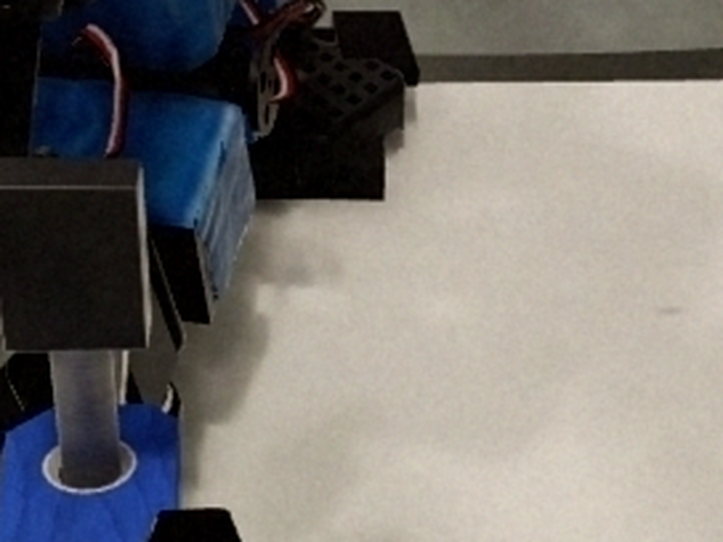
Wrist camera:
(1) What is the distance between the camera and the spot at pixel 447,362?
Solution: 38.1cm.
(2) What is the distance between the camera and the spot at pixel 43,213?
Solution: 18.5cm.
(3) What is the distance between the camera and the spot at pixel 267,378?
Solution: 37.4cm.
